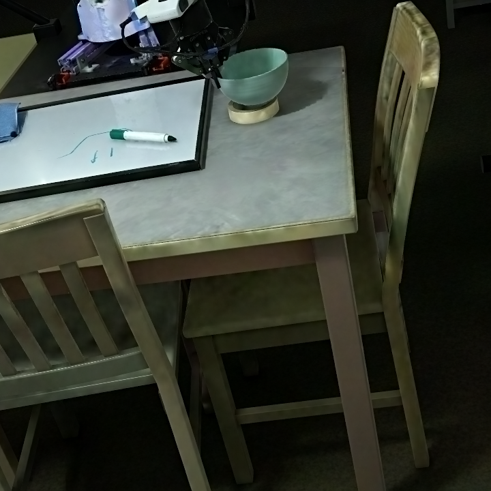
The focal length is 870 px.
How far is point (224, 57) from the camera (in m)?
1.645
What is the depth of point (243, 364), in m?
2.221
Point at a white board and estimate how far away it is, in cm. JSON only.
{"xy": [64, 157], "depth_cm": 170.2}
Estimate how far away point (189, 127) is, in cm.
171.6
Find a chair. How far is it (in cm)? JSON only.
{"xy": [412, 47], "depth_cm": 162.0}
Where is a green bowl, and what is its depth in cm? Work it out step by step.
Position in the image: (243, 83)
Endpoints: (219, 81), (287, 73)
Apparent span = sqrt((287 - 219)**2 + (81 - 73)**2) = 68 px
Real span ~ 13.3 cm
Distance from the camera = focal length * real span / apparent span = 870 * 13.3 / 68 = 170.2 cm
